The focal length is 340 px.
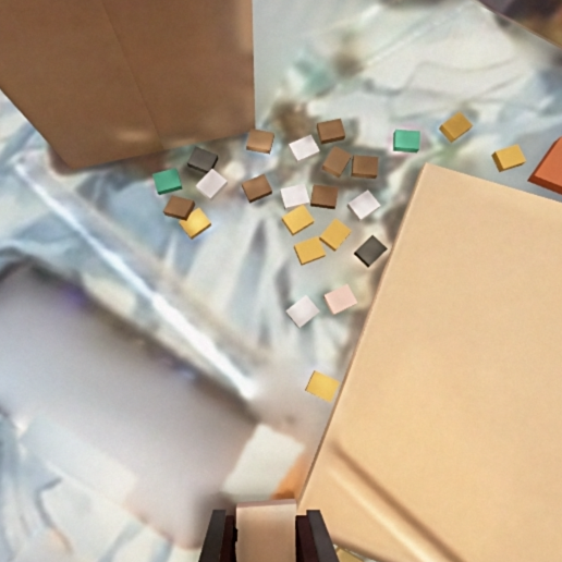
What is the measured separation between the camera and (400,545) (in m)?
0.12

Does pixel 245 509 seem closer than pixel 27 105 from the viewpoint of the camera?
Yes

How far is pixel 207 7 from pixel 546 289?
157 millimetres

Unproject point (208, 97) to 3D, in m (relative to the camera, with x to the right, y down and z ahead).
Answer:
(-0.029, -0.068, 0.141)

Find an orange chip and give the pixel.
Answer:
[560, 176]

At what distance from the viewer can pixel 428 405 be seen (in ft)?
0.43

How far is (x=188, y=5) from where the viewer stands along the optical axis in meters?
0.11

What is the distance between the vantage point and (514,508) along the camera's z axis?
121 mm

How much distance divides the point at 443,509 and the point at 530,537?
0.03m

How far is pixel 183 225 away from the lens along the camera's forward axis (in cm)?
14.7

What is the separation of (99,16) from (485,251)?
15.5 centimetres

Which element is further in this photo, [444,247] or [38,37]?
[444,247]

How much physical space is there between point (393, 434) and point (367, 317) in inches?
1.80

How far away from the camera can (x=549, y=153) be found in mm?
166

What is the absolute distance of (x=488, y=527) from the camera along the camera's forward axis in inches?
4.67

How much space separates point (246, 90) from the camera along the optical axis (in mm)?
143

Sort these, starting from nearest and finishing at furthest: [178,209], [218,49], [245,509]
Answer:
[245,509] < [218,49] < [178,209]

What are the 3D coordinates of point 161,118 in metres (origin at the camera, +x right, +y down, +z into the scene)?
(-0.048, -0.062, 0.143)
